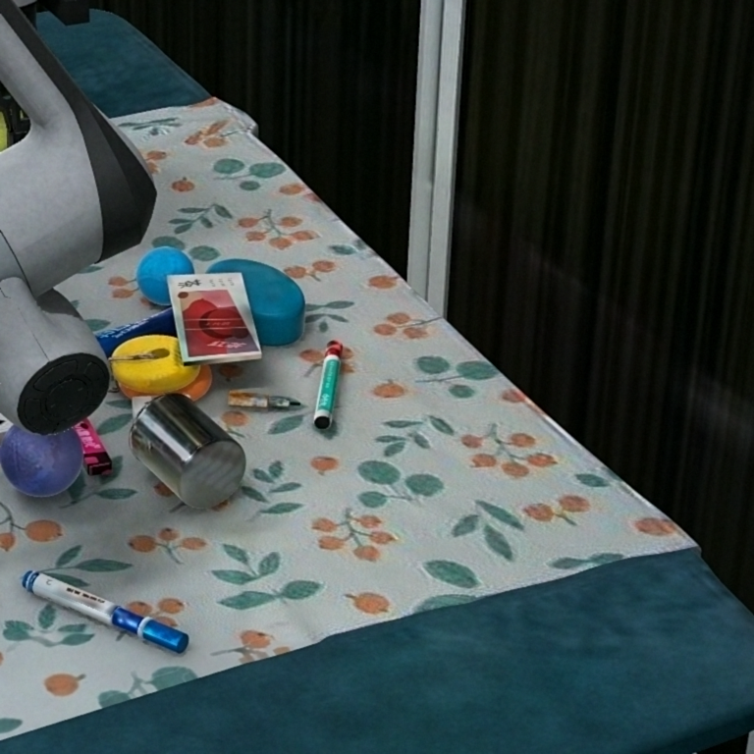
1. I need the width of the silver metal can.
0.06 m
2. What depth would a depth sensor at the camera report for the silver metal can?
1.77 m
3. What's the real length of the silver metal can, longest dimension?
0.10 m
